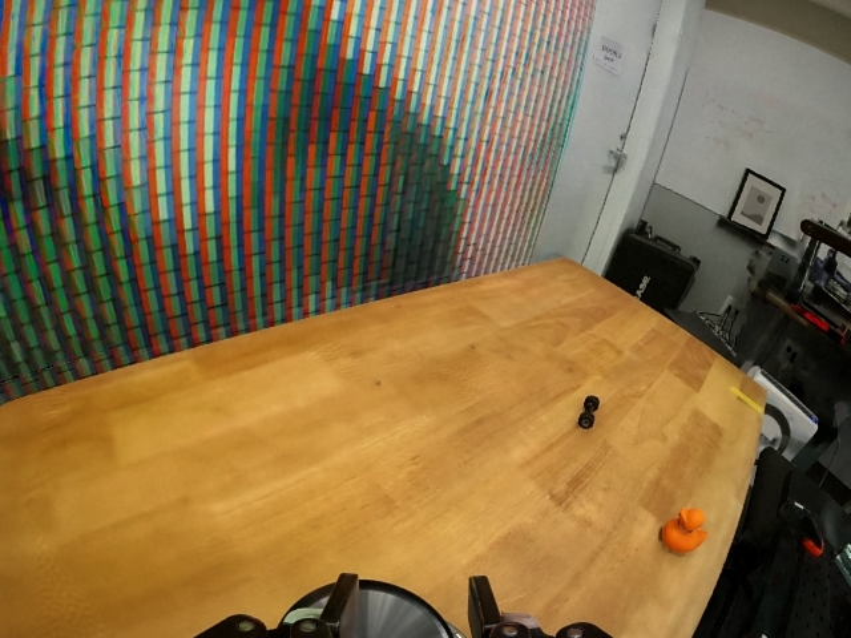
(1) Say the move that gets the fingers lined up with pixel (302, 439).
Solution: left: 11.8 centimeters, then up: 2.5 centimeters
(2) How would the gripper need to translate, in its own coordinates, for its tips to touch pixel (750, 620)?
Solution: right: 35.1 centimeters, then down: 19.5 centimeters, then forward: 12.2 centimeters
(3) Relative to my gripper, is the orange toy duck located at (678, 538) on the left or the right?
Solution: right
(4) How far in front of the tool tip does pixel (311, 479) sit along the approach axis, ignoring sideways offset?
Solution: about 20.2 centimeters
(5) Are you pointing at pixel (311, 479) closely enough that the miss is under 4.3 centimeters?
Solution: no
